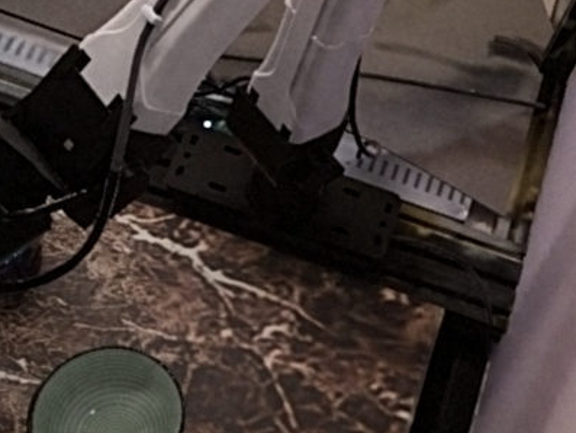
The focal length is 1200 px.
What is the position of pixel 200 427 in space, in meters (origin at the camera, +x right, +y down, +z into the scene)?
(-0.069, 0.168, 0.949)

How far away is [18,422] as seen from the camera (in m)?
0.93

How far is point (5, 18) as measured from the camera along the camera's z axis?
44.04 inches

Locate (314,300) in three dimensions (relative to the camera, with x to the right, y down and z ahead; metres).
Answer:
(0.022, 0.071, 1.020)

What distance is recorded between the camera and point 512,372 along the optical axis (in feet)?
3.08

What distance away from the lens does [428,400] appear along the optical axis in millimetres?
1084

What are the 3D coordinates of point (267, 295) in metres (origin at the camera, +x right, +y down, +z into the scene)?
(-0.017, 0.067, 1.016)

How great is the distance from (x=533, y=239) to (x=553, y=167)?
0.07m

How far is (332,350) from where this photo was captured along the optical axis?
99.9 centimetres

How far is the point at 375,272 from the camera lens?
1.05 metres

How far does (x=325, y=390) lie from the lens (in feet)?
3.21

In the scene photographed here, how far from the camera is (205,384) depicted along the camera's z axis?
3.176 ft

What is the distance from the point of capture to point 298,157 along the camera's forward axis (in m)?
0.91
